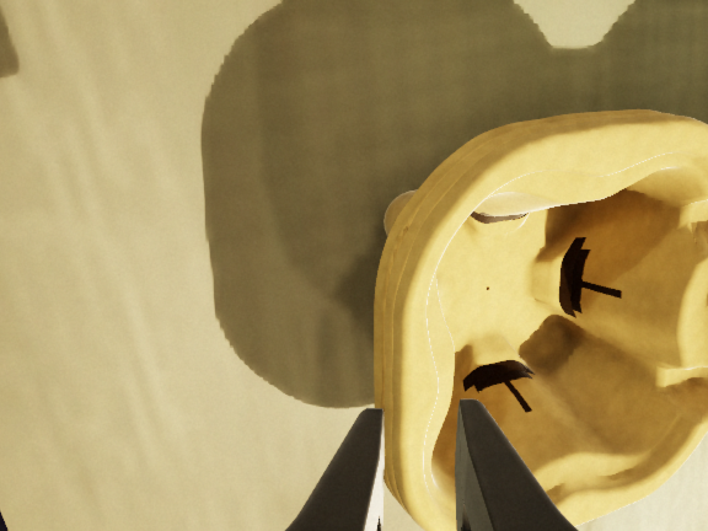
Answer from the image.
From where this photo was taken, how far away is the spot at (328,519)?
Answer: 8.2 cm.
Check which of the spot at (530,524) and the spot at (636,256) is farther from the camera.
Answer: The spot at (636,256).
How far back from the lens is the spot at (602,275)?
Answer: 21.9 cm.
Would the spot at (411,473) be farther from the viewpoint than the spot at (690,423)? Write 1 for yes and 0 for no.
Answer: 0
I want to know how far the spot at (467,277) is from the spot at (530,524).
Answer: 14.5 cm.
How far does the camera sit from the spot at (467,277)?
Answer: 21.9 cm.
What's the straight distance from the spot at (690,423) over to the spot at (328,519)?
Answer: 16.7 cm.
